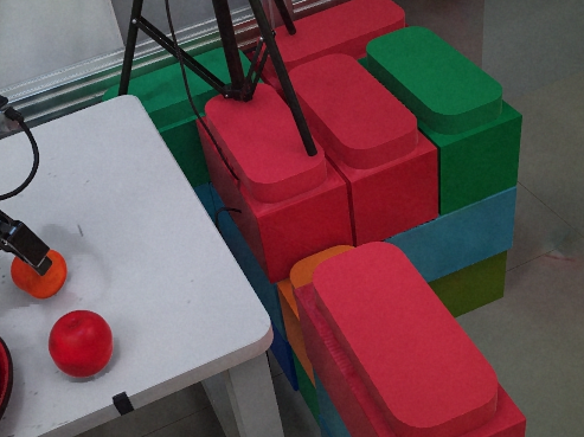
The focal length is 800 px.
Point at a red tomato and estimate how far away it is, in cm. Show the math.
Pixel: (76, 358)
Edge pixels: (81, 310), (81, 377)
Size in the image = 377 − 310 = 67 px
Real size ≈ 7.5 cm
Depth = focal length × real size ÷ size in the image = 800 × 7.5 ÷ 67 = 89.6 cm
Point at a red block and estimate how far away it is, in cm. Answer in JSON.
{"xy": [370, 322], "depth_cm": 97.0}
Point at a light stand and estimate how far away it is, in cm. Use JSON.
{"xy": [236, 90], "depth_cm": 135.8}
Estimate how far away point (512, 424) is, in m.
0.88
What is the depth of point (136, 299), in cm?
100.2
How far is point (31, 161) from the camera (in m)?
1.26
